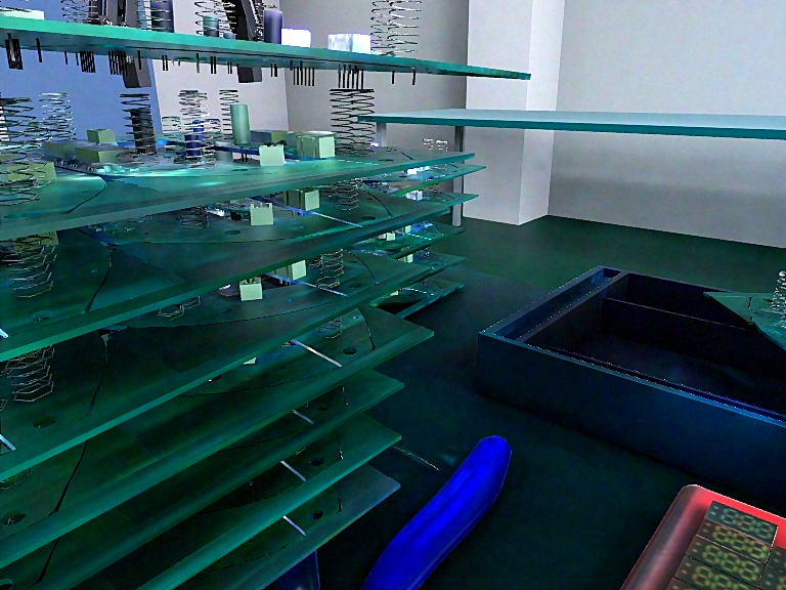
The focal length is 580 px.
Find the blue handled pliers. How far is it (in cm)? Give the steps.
Position in the image: (443, 520)
Edges: (423, 506), (461, 539)
Size in the image = sqrt((461 - 423)^2 + (539 - 506)^2) = 50 px
True size: about 1.9 cm
Distance from the camera = focal length * true size / size in the image = 580 * 1.9 / 50 = 22.0 cm
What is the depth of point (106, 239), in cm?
16.1
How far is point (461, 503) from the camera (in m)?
0.21
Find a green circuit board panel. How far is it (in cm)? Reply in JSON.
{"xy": [757, 313], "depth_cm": 29.1}
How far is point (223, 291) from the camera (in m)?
0.23
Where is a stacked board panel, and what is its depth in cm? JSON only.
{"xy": [68, 186], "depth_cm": 13.5}
